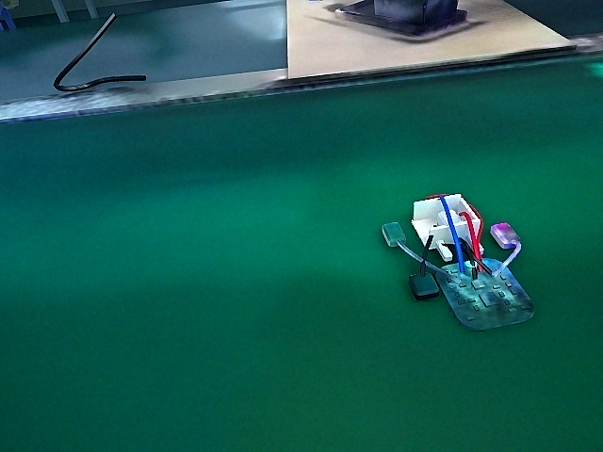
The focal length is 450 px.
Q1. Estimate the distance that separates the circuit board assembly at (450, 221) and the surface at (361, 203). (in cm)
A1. That's roughly 6.7 cm.

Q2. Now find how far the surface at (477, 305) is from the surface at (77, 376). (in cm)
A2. 19.2 cm or so.

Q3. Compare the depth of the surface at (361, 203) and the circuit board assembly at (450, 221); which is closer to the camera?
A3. The nearer one is the circuit board assembly at (450, 221).

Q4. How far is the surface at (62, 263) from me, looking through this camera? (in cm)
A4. 27.8 cm from the camera.

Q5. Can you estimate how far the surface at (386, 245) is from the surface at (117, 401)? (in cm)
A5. It's about 15.8 cm.

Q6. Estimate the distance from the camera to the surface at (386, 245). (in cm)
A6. The camera is 25.6 cm from the surface at (386, 245).

